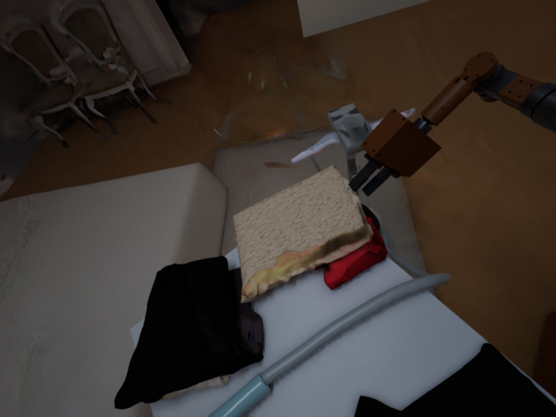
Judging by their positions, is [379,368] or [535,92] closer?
[535,92]

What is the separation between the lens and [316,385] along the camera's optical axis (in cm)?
49.2

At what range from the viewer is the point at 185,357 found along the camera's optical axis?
19.56 inches

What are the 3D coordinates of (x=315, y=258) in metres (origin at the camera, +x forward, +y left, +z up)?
(0.565, -0.081, -0.110)

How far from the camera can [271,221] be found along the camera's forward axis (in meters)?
0.634

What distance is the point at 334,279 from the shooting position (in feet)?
1.812

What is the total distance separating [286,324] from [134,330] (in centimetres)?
39.7

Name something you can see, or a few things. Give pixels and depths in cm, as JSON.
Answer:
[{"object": "long hose", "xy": [281, 369], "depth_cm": 49.3}, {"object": "black folded garment", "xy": [183, 337], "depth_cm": 51.7}, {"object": "beige knit sweater", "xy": [325, 234], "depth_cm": 56.9}, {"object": "red folded garment", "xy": [341, 269], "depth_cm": 55.5}]

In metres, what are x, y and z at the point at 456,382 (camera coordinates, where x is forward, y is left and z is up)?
(0.434, -0.299, -0.292)

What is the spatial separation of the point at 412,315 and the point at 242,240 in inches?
15.62

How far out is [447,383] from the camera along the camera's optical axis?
0.437 metres

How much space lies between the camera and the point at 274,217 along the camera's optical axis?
2.091ft

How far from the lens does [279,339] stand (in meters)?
0.554

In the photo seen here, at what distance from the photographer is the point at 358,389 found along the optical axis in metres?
0.471

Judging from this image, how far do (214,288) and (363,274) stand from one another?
33.0 cm

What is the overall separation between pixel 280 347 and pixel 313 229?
0.855ft

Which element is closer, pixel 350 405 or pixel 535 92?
pixel 535 92
